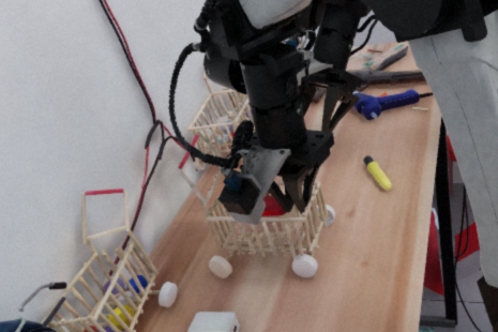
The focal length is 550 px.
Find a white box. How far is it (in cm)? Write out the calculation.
Location: (225, 322)
Endpoints: (188, 328), (238, 328)
Span in pixels = 238 - 188 = 50 px
Real span ≈ 5.7 cm
Distance = focal length · real span / span in pixels = 550 · 5.7 / 50 = 62.7 cm
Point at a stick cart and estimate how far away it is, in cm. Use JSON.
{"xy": [307, 262], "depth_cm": 66.5}
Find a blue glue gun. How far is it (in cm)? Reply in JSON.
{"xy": [370, 108], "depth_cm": 95.7}
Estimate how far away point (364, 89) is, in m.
1.070
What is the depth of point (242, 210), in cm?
57.4
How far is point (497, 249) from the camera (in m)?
0.395
